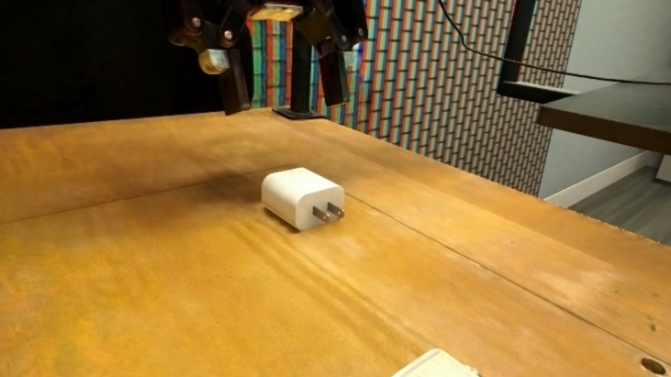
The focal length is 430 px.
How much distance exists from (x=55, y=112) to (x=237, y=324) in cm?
43.4

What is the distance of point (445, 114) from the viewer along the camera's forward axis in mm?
1180

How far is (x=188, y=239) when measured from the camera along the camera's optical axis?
0.263 metres

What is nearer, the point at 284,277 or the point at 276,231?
the point at 284,277

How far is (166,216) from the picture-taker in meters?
0.290

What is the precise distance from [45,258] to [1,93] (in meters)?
0.320

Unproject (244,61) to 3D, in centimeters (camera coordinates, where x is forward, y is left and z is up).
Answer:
(63.4, 13.5, 18.9)

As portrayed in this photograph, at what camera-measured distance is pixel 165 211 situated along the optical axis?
0.296 meters

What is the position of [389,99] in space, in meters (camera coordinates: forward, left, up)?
(1.013, -0.130, 0.212)

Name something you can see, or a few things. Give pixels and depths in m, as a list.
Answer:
- white charger block [305, 187]: 0.283 m

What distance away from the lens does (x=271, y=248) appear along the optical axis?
0.262 meters

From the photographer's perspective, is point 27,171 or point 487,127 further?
point 487,127

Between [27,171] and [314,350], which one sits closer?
[314,350]

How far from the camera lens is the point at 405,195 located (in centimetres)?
35.4

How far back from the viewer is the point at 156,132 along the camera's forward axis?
463 mm

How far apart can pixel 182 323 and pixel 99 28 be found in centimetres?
44.3

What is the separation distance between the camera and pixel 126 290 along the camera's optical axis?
0.214m

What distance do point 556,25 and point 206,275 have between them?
5.251 feet
